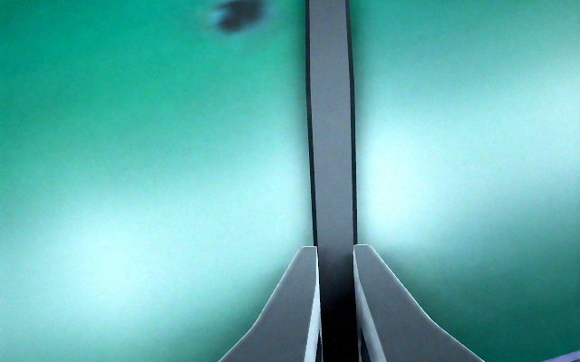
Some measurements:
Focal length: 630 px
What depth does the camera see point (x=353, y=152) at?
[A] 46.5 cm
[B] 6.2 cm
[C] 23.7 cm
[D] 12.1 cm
D
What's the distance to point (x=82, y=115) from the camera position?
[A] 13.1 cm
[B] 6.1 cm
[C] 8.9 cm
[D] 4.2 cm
A
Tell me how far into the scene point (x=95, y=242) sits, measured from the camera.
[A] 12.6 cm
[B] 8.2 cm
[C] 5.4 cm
A
